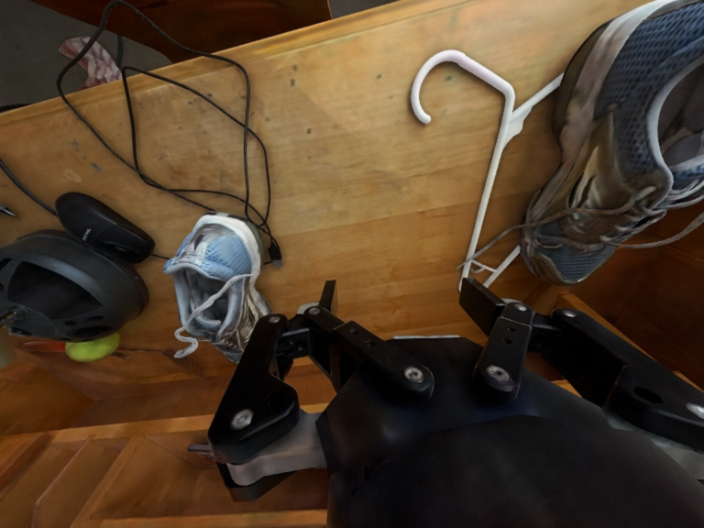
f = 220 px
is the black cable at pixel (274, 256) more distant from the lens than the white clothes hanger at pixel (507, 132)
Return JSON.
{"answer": true}
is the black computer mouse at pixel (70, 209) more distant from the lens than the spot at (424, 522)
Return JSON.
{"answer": true}
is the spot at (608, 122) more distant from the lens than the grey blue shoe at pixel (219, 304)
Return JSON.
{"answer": false}
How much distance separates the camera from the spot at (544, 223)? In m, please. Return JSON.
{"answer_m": 0.254}
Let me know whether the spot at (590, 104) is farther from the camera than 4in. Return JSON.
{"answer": true}
